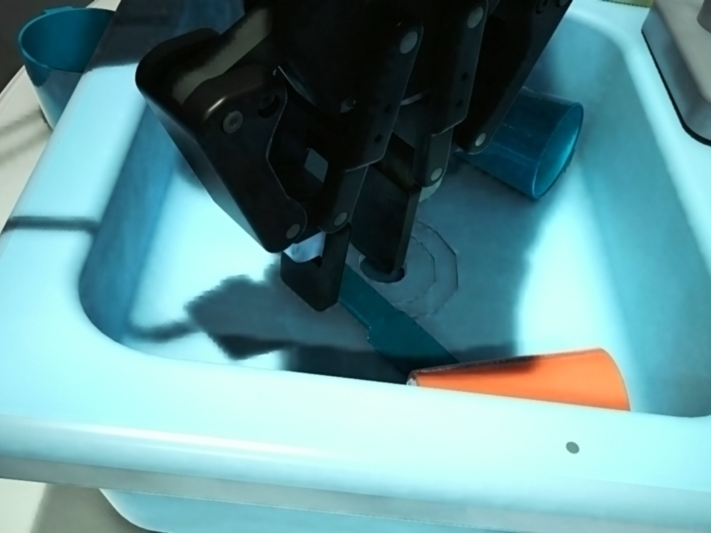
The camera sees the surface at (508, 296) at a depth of 291 mm.
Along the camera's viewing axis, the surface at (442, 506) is 170 mm out.
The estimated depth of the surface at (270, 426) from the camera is 168 mm.
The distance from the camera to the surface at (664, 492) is 171 mm.
